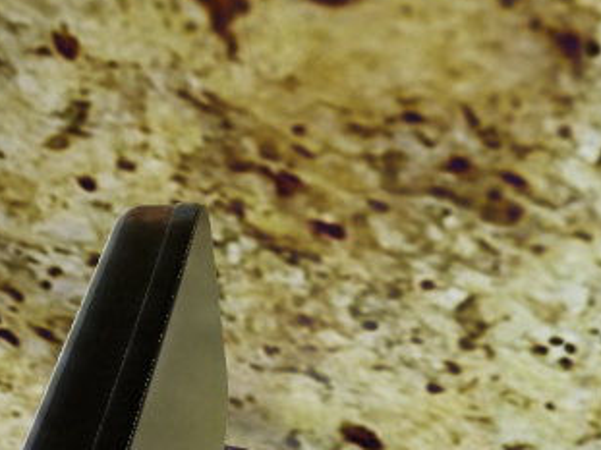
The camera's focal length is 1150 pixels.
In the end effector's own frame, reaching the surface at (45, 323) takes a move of 10 cm left, 13 cm down and 16 cm forward.
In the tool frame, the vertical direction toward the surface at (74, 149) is down.
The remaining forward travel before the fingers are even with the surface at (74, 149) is 15 cm.
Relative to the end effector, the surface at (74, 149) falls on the left.
